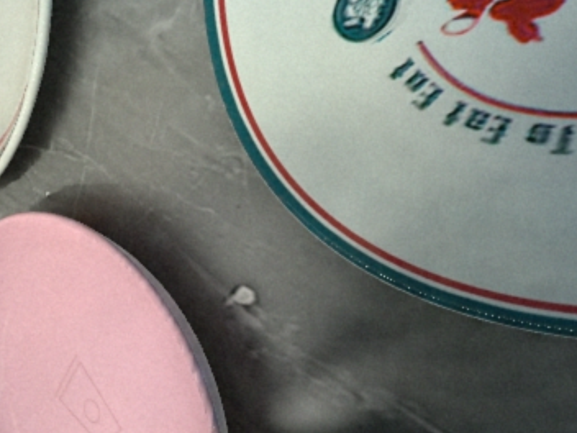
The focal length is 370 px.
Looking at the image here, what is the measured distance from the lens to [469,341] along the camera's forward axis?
0.115 m

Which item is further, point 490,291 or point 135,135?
point 135,135

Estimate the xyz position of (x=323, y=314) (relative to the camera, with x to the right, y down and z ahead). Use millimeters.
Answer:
(11, 36, 131)

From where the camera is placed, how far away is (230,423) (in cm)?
14.3

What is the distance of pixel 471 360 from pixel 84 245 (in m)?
0.159

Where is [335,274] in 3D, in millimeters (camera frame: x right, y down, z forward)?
(14, 22, 130)

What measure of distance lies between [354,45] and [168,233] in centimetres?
9.7

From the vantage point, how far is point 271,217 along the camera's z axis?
139mm

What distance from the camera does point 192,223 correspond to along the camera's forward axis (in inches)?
5.98

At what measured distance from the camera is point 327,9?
0.413ft

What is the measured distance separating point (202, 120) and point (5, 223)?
0.103 meters

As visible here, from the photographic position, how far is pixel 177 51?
15.7 cm

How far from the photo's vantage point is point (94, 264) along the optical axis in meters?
0.163

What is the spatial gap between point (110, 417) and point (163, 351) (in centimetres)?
5.3

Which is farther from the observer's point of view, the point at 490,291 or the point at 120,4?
the point at 120,4

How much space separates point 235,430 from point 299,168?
0.109 m

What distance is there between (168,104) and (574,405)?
169 mm

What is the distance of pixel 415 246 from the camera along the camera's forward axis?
103mm

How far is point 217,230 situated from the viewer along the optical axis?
14.7 cm

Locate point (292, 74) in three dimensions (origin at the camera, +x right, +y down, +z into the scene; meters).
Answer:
(-0.001, -0.041, 0.124)
